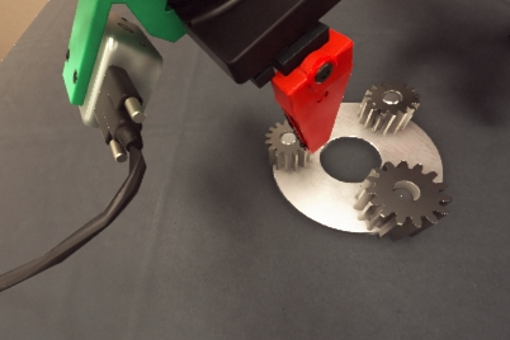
the gear at pixel (391, 116) width, estimated: 4.2 cm
viewer distance to the gear at pixel (391, 116): 19.9 cm
